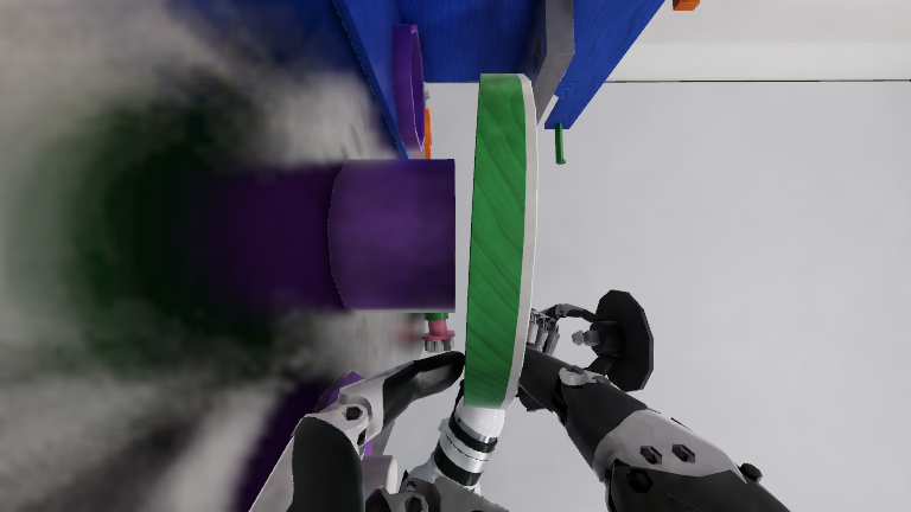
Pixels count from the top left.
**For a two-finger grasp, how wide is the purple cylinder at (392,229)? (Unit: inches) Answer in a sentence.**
The physical width of the purple cylinder at (392,229) comes out to 2 in.

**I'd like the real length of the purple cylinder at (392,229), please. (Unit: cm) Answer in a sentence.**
The length of the purple cylinder at (392,229) is about 6 cm.

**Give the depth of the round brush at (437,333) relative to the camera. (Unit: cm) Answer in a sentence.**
The distance between the lens and the round brush at (437,333) is 38 cm.

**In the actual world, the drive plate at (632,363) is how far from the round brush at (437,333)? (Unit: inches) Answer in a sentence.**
The real-world distance between the drive plate at (632,363) and the round brush at (437,333) is approximately 9 in.

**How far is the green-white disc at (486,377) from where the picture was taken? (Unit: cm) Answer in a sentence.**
The range from the camera to the green-white disc at (486,377) is 8 cm.

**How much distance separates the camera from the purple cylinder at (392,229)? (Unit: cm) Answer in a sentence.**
From where the picture was taken, the purple cylinder at (392,229) is about 10 cm away.

